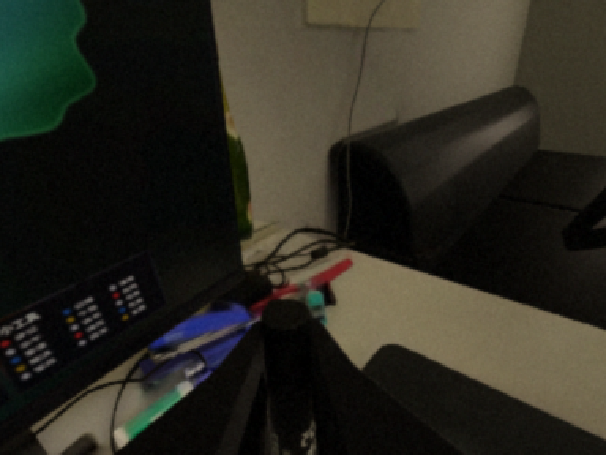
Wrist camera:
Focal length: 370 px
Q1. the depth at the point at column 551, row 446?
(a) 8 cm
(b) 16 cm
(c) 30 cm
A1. c

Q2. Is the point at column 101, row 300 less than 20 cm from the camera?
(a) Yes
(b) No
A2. b

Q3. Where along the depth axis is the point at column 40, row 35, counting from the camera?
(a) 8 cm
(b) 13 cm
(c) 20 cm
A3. c

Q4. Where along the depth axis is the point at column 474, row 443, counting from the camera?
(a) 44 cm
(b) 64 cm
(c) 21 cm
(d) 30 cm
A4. d

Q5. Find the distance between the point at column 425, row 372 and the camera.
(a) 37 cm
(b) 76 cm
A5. a

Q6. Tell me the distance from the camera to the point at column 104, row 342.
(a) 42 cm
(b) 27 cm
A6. b

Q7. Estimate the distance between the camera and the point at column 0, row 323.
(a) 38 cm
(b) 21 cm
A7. b

